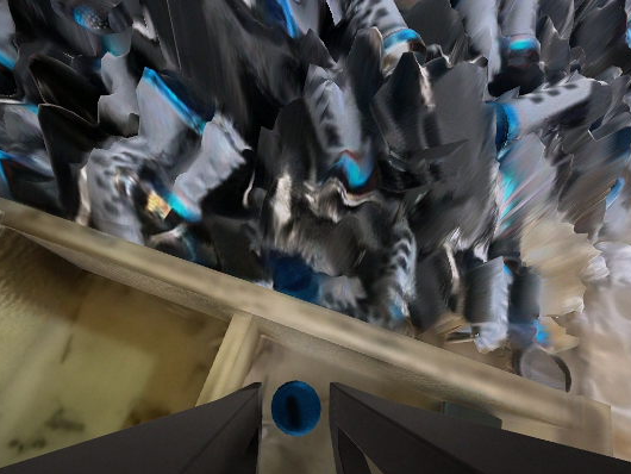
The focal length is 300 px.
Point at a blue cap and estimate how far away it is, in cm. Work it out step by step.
Position in the image: (286, 403)
Edges: (273, 419), (318, 396)
Size in pixels = √((318 − 273)² + (419 − 396)²) = 51 px
Real size ≈ 1.5 cm
Depth = focal length × real size / size in pixels = 300 × 1.5 / 51 = 8.8 cm
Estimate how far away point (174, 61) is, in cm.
9.0
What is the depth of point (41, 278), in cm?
10.1
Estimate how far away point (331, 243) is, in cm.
9.4
